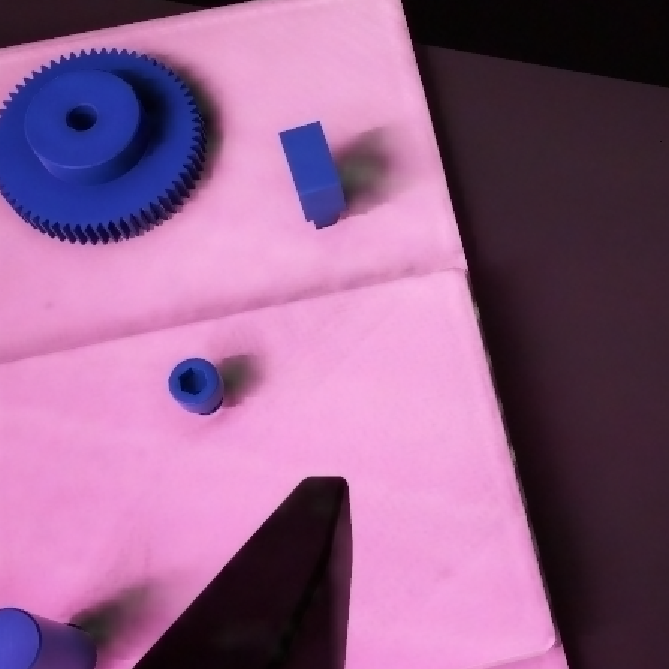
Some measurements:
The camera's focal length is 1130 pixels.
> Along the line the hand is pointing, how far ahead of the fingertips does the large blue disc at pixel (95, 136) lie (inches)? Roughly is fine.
Roughly 9 inches.
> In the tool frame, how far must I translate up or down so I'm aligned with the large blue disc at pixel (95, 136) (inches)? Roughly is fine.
2 inches down.
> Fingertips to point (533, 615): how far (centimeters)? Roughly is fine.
Roughly 18 centimeters.
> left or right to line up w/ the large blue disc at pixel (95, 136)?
Left.
